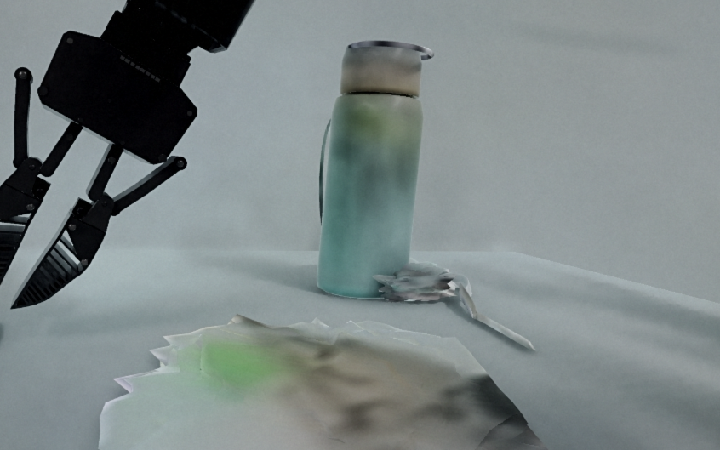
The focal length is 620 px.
Seen from the camera, of the surface at (544, 185) and the water bottle near (349, 226) the further one is the surface at (544, 185).
Seen from the camera, of the surface at (255, 207) and the surface at (611, 162) the further one is the surface at (611, 162).
Seen from the camera, of the surface at (669, 206) and the surface at (306, 325) the further one is the surface at (669, 206).
Seen from the camera, of the surface at (232, 325) and the surface at (568, 392) the further one is the surface at (232, 325).
distance from the water bottle near (349, 226) to the surface at (232, 325) is roughly 6.3 in
